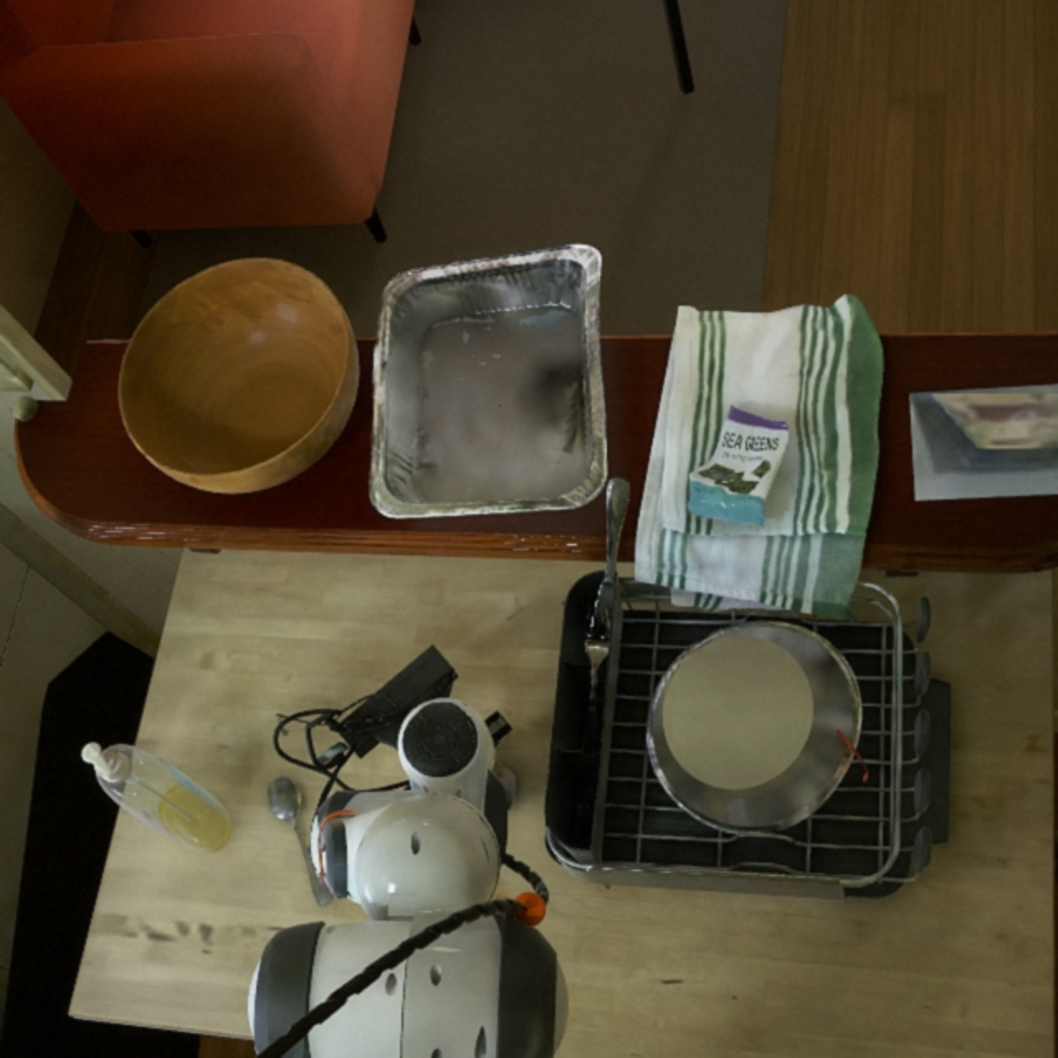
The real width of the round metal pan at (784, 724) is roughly 0.2 m.
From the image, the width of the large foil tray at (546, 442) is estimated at 0.3 m.
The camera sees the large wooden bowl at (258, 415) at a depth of 1.8 m.
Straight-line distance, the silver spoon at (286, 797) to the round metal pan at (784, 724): 0.6 m.
